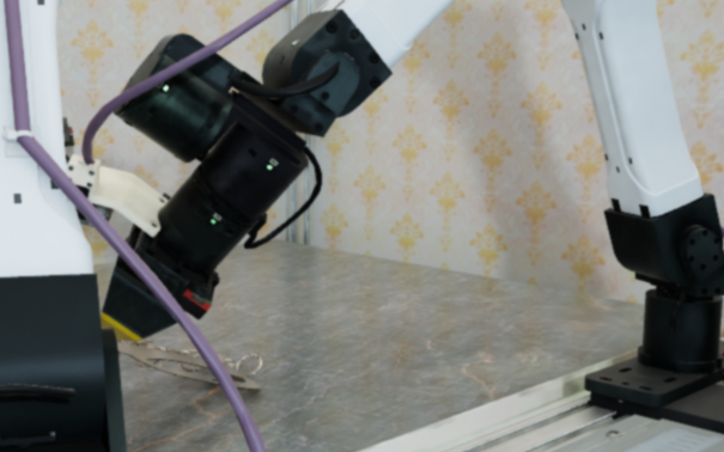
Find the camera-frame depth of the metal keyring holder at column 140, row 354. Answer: 84 cm
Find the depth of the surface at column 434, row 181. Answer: 150 cm
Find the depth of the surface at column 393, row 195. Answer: 155 cm
